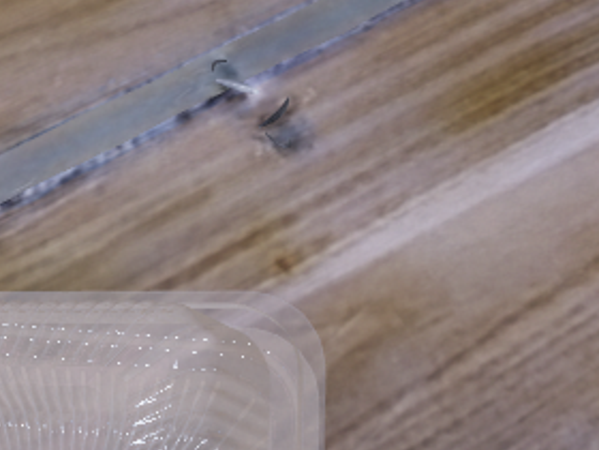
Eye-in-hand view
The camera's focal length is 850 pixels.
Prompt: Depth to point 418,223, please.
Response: roughly 28.4 centimeters

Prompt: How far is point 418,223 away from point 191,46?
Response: roughly 10.0 centimeters

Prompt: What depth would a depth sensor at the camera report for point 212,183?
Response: roughly 28.1 centimeters

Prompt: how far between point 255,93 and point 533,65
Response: roughly 9.8 centimeters

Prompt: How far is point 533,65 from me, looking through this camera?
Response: roughly 31.6 centimeters

